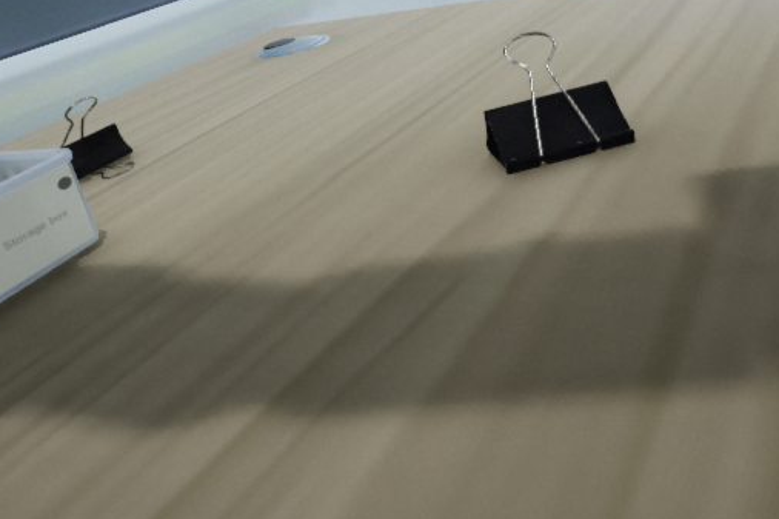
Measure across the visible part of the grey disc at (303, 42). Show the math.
Real size ≈ 6.1 cm
Edges: (260, 51), (329, 38)
Size in the image = √((329 - 260)² + (51 - 38)²) = 70 px
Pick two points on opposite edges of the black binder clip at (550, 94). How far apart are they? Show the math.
Real size ≈ 5.0 cm
Edges: (483, 112), (606, 81)
Size in the image = √((606 - 483)² + (112 - 81)²) = 127 px
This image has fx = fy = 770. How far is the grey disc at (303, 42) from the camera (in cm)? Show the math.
Distance from the camera = focal length × real size / size in the image = 770 × 6.1 / 70 = 67.1 cm
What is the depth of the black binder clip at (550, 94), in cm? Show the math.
Distance from the camera = focal length × real size / size in the image = 770 × 5.0 / 127 = 30.3 cm
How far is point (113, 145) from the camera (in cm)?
43.7
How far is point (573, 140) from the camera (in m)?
0.290
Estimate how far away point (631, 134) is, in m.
0.287
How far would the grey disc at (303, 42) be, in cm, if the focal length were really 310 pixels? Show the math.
Distance from the camera = focal length × real size / size in the image = 310 × 6.1 / 70 = 27.0 cm
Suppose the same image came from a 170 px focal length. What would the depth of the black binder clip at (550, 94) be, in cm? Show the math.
Distance from the camera = focal length × real size / size in the image = 170 × 5.0 / 127 = 6.7 cm
